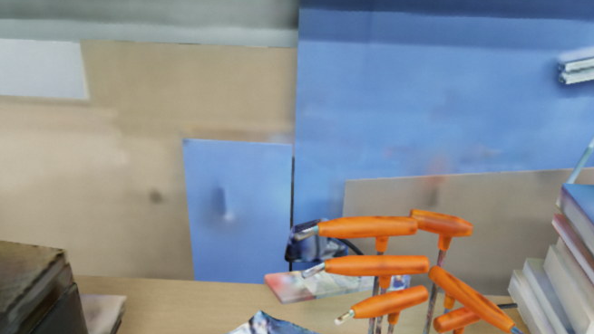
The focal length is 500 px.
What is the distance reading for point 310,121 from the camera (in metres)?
0.88

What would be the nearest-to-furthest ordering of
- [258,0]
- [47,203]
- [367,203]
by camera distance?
1. [258,0]
2. [367,203]
3. [47,203]

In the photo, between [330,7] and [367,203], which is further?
[367,203]

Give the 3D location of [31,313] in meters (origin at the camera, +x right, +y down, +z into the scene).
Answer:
(-0.233, 0.129, 0.445)

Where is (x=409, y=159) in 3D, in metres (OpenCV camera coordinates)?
(0.205, -0.013, 0.913)

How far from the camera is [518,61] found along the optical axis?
2.679ft

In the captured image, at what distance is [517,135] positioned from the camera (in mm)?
881

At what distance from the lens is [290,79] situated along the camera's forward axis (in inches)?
35.30

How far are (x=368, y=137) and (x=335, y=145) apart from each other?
60mm

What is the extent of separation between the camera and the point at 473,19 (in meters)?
0.79

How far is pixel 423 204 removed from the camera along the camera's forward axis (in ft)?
3.00

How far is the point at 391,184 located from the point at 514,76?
0.27 metres

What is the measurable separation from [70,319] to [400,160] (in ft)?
1.99

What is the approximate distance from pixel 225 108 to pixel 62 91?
0.993 ft

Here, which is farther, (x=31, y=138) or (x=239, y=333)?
(x=31, y=138)

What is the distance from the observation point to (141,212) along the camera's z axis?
1.05m

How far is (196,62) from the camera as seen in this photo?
2.917 feet
